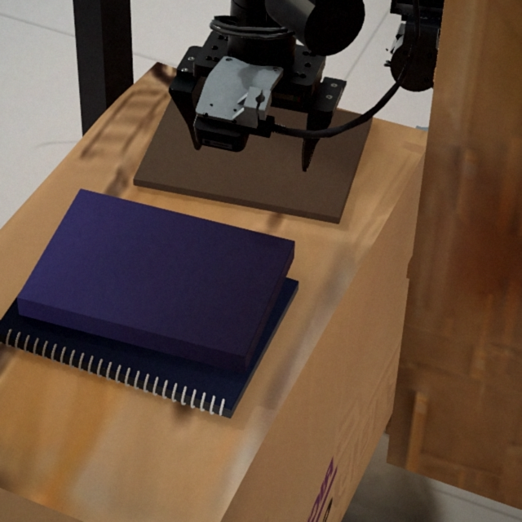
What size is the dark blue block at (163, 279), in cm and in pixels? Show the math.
Physical span ~ 20.4 cm
Endpoints: (45, 248), (273, 308)
Span in the image = sqrt((273 - 45)**2 + (308 - 248)**2) = 236 px
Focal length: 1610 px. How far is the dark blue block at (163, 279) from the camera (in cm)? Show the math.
Depth = focal length * physical span / span in the image = 1610 * 20.4 / 236 = 139.2 cm
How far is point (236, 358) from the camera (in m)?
1.303
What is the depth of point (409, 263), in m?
1.575
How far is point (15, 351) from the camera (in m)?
1.341
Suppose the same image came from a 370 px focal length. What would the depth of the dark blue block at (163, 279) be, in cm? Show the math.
Depth = focal length * physical span / span in the image = 370 * 20.4 / 236 = 32.0 cm
